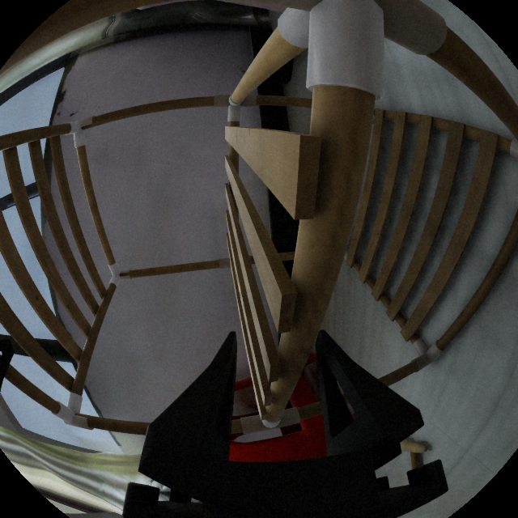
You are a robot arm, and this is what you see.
### From the jaws, how far left or right is pixel (464, 125)?
It's 23.1 cm right.

### How far must I translate sideways so my jaws align with pixel (68, 193)?
32.4 cm left, more or less.

### Wrist camera view: which way, up or down, to aim the gripper at pixel (464, 125)?
Go up.

### Does pixel (85, 262) lie on the left-hand or right-hand side of the gripper?
I'd say left.

